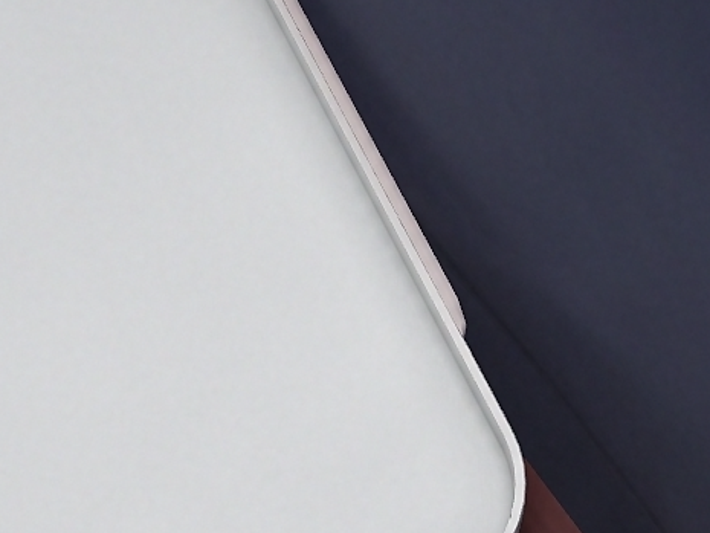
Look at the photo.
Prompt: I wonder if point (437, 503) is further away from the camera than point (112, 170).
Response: No.

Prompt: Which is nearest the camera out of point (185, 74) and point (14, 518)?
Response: Point (14, 518) is closest.

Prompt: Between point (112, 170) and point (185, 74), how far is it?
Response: approx 2.2 cm

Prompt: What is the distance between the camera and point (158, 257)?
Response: It's 20.8 cm away.

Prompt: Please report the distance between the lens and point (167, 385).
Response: Looks like 19.8 cm.

